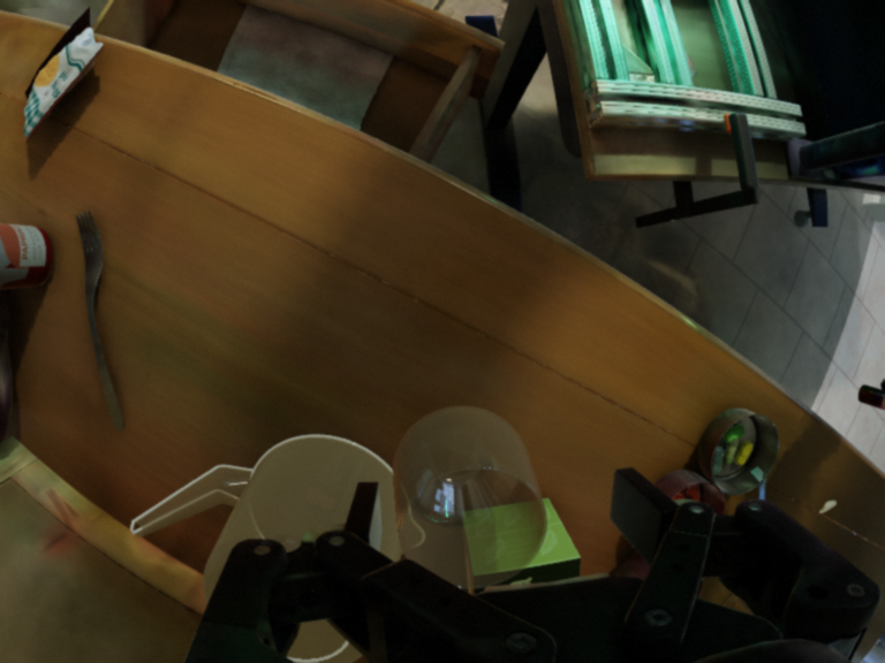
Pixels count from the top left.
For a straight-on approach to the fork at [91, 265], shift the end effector twenty-nine centimetres left and ten centimetres up.
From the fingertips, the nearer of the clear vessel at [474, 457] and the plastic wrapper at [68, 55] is the clear vessel.
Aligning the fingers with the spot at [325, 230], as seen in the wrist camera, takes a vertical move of twelve centimetres up.
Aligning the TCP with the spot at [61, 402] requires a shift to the left.
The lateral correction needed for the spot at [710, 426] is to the right.
